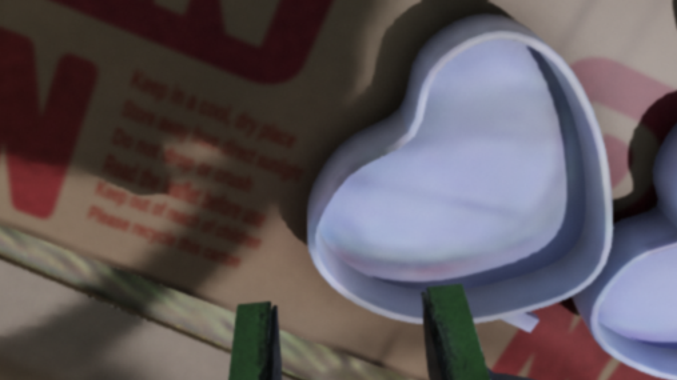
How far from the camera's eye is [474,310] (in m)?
0.212

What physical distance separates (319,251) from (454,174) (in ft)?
0.142

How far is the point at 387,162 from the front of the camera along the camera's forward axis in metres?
0.202

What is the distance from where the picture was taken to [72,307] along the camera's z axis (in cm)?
22.8

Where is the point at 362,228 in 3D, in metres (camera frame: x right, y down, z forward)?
(0.007, 0.011, 0.211)

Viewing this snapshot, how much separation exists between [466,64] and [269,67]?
0.169ft

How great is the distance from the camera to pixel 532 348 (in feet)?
0.784

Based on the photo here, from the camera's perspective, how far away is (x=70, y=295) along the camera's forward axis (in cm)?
22.6

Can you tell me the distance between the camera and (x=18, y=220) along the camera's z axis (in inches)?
8.27

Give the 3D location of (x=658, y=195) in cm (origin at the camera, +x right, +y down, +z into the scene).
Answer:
(9.3, 0.2, 21.4)

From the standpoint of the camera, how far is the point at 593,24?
193 mm

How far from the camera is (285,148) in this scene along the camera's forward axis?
204mm

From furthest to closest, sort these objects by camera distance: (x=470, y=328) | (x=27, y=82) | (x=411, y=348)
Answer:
(x=411, y=348) → (x=27, y=82) → (x=470, y=328)

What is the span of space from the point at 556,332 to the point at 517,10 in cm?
10.6

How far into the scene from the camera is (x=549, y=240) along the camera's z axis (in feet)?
0.707

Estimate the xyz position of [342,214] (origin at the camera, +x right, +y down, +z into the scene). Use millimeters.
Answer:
(1, 7, 209)

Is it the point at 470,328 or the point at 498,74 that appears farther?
the point at 498,74

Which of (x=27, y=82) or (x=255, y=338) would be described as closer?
(x=255, y=338)

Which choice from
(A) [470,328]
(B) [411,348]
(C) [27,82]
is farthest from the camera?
(B) [411,348]

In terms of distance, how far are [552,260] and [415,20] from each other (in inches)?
3.28

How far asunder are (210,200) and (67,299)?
5.8 cm

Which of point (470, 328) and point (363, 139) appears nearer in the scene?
point (470, 328)

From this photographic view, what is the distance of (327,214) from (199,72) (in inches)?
2.07
